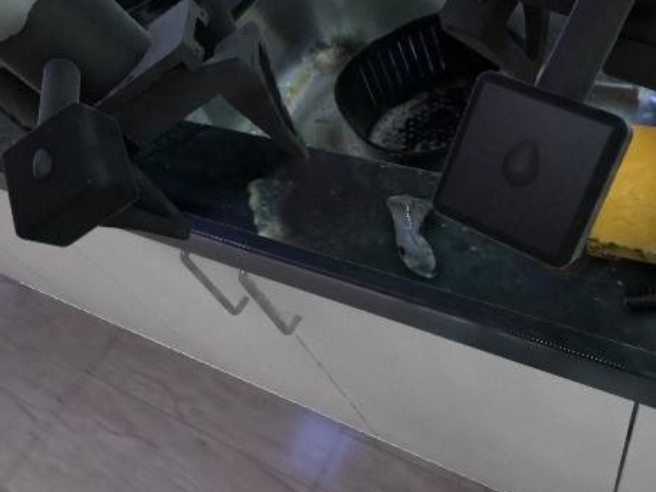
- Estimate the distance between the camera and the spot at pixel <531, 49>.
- Roughly 25.7cm
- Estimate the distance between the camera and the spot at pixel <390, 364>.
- Roughly 69.3cm
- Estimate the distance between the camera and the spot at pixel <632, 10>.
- Roughly 15.6cm
